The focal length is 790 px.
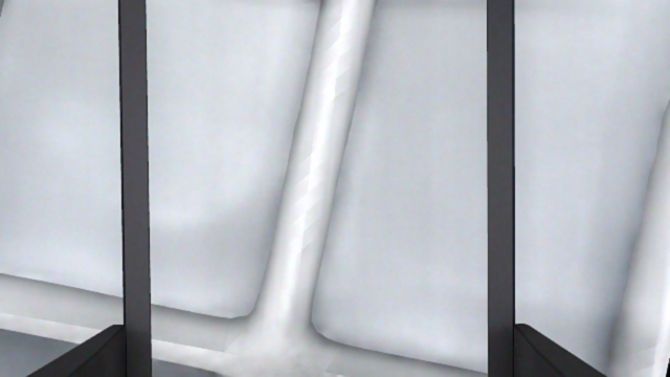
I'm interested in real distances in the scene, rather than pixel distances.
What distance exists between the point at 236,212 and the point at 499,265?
0.08 meters

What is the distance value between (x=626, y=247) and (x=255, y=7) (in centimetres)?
11.7

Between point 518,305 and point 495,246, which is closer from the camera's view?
point 495,246

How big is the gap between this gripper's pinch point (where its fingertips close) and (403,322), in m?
0.06

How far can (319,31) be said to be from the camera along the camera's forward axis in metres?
0.20

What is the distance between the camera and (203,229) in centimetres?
20.8

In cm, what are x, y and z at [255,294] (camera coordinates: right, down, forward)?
(-2.1, 2.8, 20.9)

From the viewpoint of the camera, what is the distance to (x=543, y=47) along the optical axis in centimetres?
20.9

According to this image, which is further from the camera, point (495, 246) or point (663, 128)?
point (663, 128)

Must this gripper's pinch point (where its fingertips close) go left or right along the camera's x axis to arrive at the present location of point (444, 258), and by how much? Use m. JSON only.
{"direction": "right", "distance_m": 0.032}

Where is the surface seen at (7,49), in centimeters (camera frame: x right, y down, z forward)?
(-8.5, -3.6, 20.6)

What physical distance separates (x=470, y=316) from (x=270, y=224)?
2.31 inches

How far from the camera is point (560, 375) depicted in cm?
12.2

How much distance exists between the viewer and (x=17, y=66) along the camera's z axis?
206 millimetres

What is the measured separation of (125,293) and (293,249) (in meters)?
0.06

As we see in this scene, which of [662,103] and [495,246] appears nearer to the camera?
[495,246]

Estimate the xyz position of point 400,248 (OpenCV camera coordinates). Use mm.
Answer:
(17, 16, 210)

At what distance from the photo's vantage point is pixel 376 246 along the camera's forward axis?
0.21 meters

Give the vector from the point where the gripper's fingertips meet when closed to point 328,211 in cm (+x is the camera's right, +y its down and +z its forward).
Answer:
(0.1, -2.6, 4.9)

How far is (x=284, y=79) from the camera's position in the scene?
0.21 m

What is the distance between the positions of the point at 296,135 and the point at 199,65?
0.03 meters

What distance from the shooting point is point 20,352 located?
20.8 centimetres

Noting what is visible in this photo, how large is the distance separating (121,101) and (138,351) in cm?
4.8

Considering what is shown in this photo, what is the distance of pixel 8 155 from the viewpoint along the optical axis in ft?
0.68
